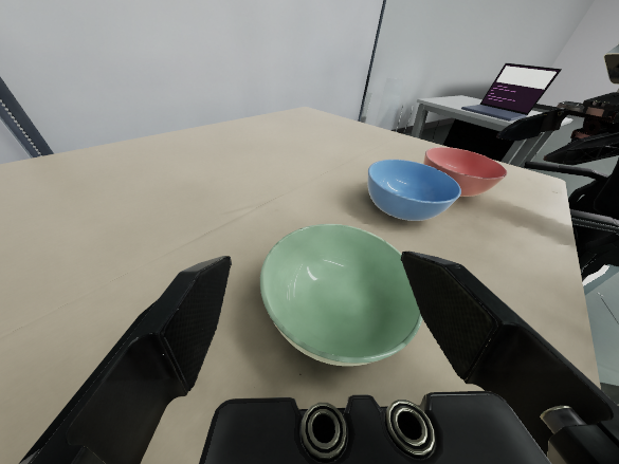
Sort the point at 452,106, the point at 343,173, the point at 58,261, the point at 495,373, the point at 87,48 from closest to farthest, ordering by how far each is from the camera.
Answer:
the point at 495,373, the point at 58,261, the point at 343,173, the point at 87,48, the point at 452,106

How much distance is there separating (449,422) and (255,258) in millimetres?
252

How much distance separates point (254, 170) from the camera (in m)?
0.431

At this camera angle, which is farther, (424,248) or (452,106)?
(452,106)

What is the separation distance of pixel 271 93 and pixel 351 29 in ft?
1.863

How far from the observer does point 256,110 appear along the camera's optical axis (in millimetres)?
878

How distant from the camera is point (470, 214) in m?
0.373

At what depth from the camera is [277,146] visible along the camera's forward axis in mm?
535

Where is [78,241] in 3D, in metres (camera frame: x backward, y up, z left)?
(-0.261, -0.011, 0.279)

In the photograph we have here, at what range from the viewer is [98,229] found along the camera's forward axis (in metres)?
0.278

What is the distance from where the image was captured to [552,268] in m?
0.289

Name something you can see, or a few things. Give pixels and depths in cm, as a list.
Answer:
- laptop (525, 92): 126.2 cm
- blue bowl (426, 195): 37.2 cm
- green bowl (345, 282): 23.9 cm

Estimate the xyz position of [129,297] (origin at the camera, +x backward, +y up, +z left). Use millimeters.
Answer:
(-213, -65, 177)

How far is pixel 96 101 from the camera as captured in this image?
0.533m

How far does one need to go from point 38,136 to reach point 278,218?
0.623 meters

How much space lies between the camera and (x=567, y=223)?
1.227 ft

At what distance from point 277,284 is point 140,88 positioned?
2.343 feet

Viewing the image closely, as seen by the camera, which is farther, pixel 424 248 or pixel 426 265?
pixel 424 248
